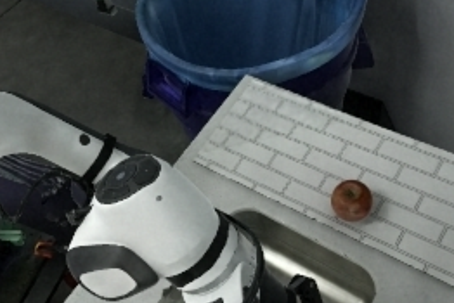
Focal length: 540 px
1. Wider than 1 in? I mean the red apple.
yep
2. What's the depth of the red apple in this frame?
I'd estimate 33.5 in.
